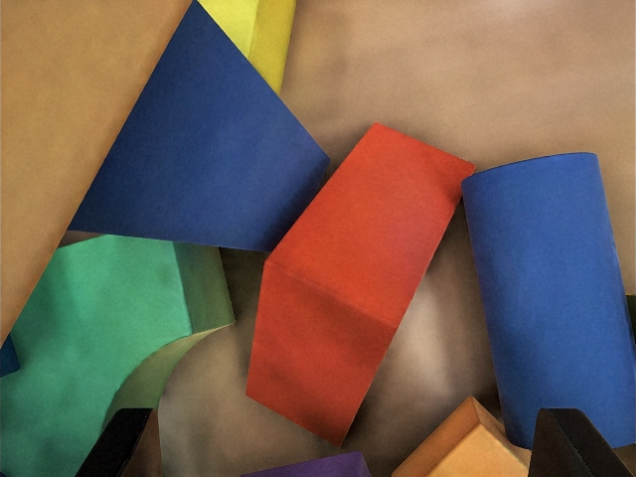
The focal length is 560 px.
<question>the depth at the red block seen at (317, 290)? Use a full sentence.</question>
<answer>Judging by eye, the red block seen at (317, 290) is 137 mm from the camera.</answer>
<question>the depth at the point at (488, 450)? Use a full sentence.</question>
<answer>Judging by eye, the point at (488, 450) is 142 mm from the camera.</answer>
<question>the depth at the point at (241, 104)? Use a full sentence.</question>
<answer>Judging by eye, the point at (241, 104) is 106 mm from the camera.</answer>
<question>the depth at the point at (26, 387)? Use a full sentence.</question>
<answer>Judging by eye, the point at (26, 387) is 168 mm from the camera.</answer>
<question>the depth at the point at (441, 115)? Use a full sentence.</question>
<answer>Judging by eye, the point at (441, 115) is 186 mm from the camera.</answer>
